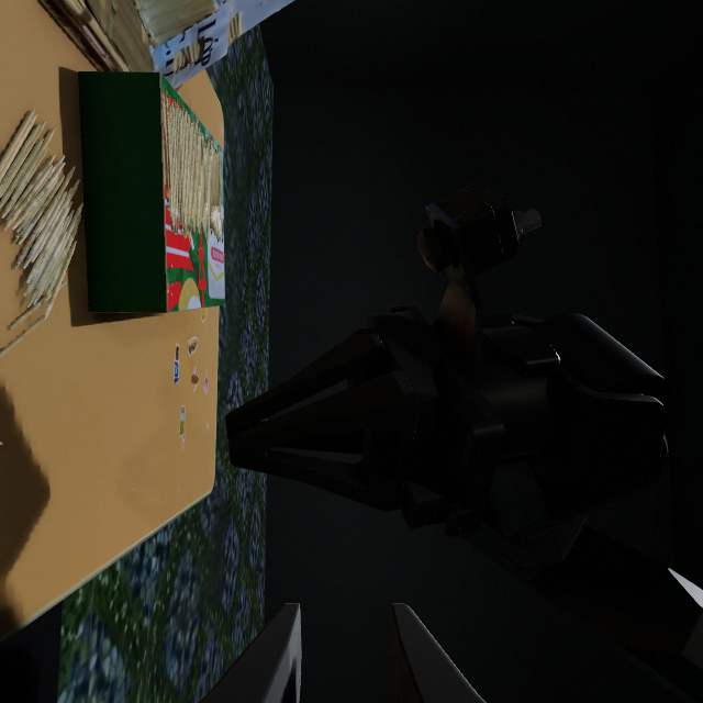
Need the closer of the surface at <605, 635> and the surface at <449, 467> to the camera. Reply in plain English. That's the surface at <449, 467>.
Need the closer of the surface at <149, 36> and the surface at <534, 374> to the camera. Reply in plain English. That's the surface at <534, 374>.
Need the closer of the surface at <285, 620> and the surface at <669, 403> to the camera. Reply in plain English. That's the surface at <285, 620>.
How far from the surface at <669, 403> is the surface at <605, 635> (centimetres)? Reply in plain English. Best guess: 32.7 centimetres.
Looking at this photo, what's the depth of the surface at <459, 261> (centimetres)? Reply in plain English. It's 20.1 centimetres away.
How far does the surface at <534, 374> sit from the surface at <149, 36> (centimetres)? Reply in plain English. They're about 26.4 centimetres apart.
